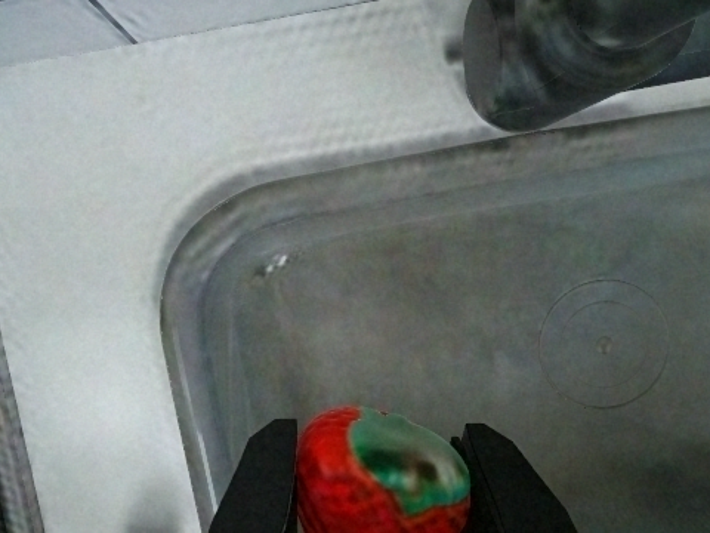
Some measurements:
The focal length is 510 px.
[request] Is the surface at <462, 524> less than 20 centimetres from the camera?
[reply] Yes.
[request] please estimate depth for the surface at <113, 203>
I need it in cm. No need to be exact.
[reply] The camera is 15 centimetres from the surface at <113, 203>.
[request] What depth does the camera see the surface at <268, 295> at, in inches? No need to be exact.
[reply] Roughly 9 inches from the viewpoint.
